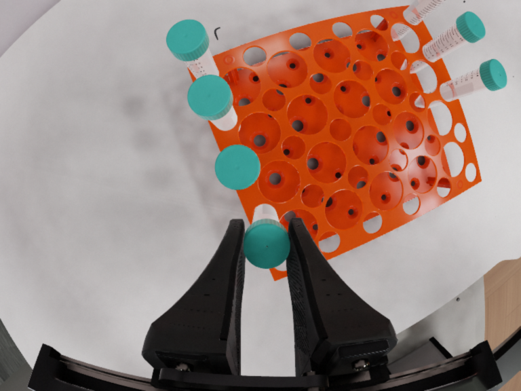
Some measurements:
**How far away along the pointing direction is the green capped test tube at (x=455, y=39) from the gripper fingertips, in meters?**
The remaining forward travel before the fingers are even with the green capped test tube at (x=455, y=39) is 0.078 meters.

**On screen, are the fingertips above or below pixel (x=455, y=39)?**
The fingertips appear below pixel (x=455, y=39) in the camera image.

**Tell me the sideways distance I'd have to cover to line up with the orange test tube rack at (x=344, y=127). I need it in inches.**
The side offset from the fingertips to the orange test tube rack at (x=344, y=127) works out to 2.9 inches to the right.

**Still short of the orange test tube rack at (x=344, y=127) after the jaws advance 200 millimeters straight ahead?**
no

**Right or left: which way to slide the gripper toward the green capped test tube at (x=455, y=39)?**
The side of the gripper that the green capped test tube at (x=455, y=39) is on is the right.

